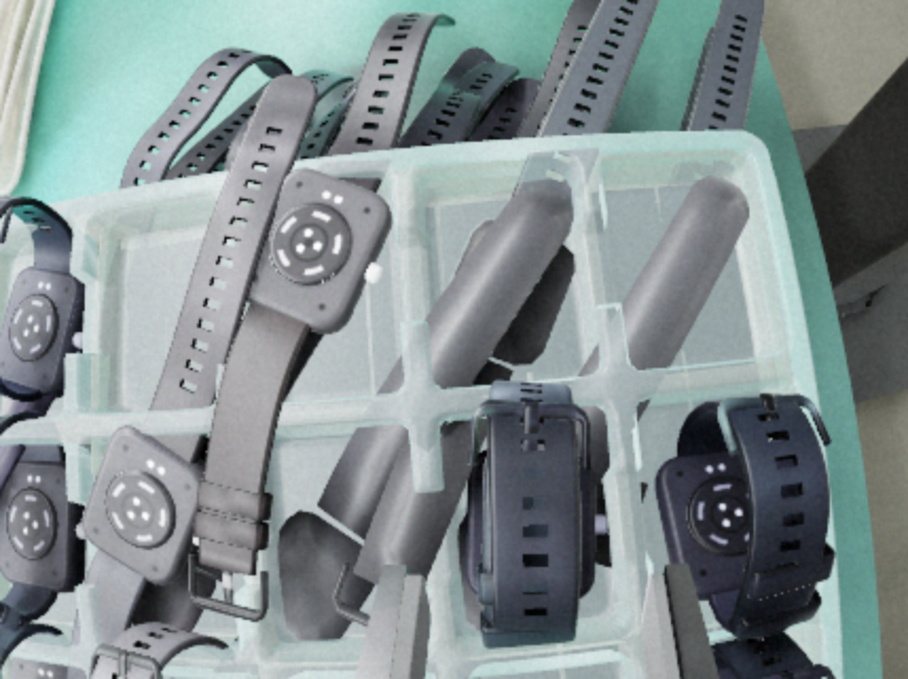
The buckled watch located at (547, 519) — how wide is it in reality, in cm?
About 3.7 centimetres.
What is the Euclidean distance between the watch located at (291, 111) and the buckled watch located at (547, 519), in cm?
About 14.6 centimetres, straight-line.
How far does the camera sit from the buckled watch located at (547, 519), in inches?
Its depth is about 5.6 inches.
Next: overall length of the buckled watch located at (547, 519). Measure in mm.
64 millimetres.
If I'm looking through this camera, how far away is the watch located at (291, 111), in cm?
19.5 centimetres.
